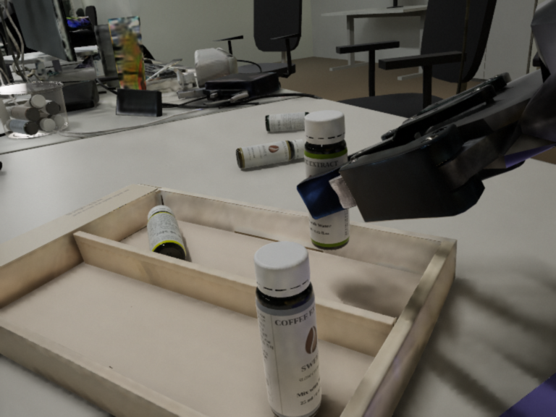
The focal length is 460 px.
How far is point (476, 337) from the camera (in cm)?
24.1
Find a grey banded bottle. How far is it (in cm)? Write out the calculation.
Location: (284, 334)
Endpoints: (262, 353), (318, 348)
Size in the image = √((318 − 262)² + (353 − 348)²) = 56 px
Real size ≈ 2.3 cm
Depth = focal length × real size ÷ size in the image = 460 × 2.3 ÷ 56 = 18.9 cm
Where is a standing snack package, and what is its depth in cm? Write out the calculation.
Location: (135, 74)
Endpoints: (114, 55), (143, 52)
Size in the image = √((143 − 114)² + (55 − 52)²) = 29 px
Real size ≈ 6.5 cm
Depth = focal length × real size ÷ size in the image = 460 × 6.5 ÷ 29 = 103.1 cm
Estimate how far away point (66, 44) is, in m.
1.001
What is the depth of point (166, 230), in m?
0.332
